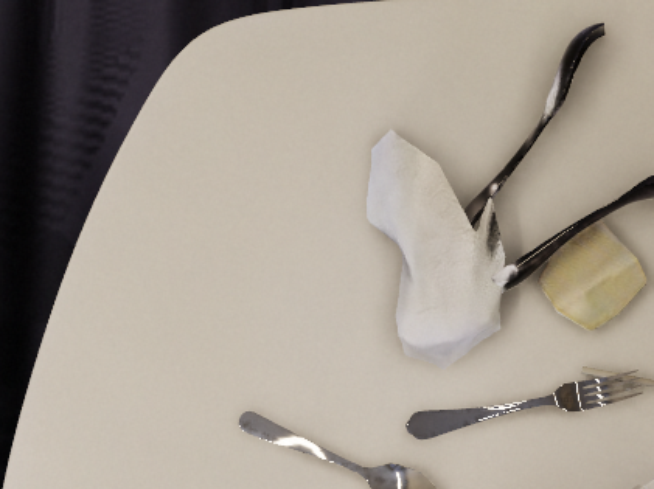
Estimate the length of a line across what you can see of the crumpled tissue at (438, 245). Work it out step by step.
Actual size ≈ 16.7 cm
Edge pixels: (412, 146), (467, 352)
Apparent size = √((467 − 412)² + (352 − 146)²) = 213 px
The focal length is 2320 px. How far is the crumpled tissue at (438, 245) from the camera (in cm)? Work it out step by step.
Distance from the camera = focal length × actual size / apparent size = 2320 × 16.7 / 213 = 181.9 cm
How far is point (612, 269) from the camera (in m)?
1.793
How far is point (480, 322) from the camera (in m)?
1.781
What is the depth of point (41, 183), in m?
2.672
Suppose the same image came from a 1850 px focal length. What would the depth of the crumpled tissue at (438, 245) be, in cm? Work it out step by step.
Distance from the camera = focal length × actual size / apparent size = 1850 × 16.7 / 213 = 145.0 cm
